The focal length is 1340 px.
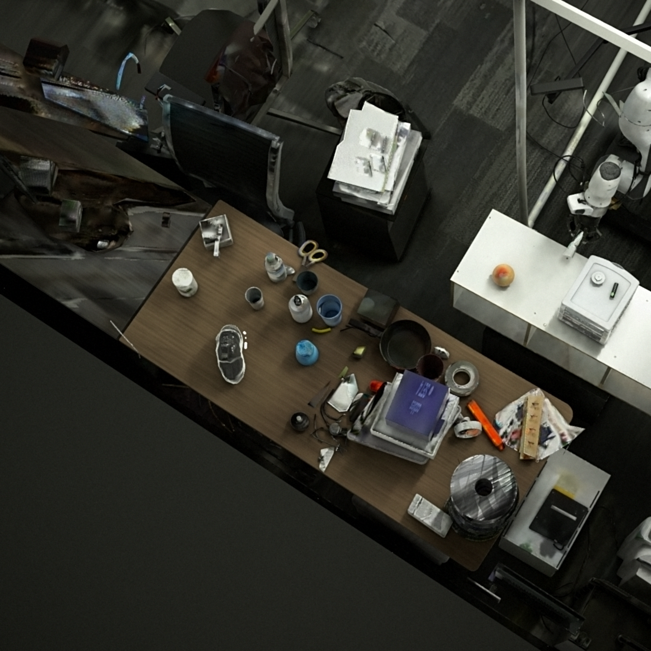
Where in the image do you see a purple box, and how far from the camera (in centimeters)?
(417, 394), 429.3 centimeters

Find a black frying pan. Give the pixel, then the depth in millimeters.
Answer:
(407, 342), 4597 millimeters

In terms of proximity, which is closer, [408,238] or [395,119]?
[395,119]

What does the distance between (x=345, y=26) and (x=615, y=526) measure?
2371 mm

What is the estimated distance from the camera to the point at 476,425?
14.503 ft

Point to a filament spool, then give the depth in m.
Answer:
(492,467), 4.053 m

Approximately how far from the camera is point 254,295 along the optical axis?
15.278ft

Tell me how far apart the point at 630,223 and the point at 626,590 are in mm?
1441

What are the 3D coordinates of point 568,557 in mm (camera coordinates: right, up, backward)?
(916, -874, -5061)

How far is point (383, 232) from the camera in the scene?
515.5 cm

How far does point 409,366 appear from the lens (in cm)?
457.4

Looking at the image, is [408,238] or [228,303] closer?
[228,303]

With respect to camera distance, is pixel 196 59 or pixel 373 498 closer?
pixel 373 498

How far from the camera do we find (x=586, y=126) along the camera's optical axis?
549.6 centimetres

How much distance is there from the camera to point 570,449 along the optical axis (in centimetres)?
517.1

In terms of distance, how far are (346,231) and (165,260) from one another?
0.88 meters

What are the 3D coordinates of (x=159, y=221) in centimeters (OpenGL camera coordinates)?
(-59.3, 37.2, -480.2)

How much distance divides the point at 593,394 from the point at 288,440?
1103mm

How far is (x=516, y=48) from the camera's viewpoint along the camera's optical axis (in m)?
4.00

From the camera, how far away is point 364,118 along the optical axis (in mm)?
4939
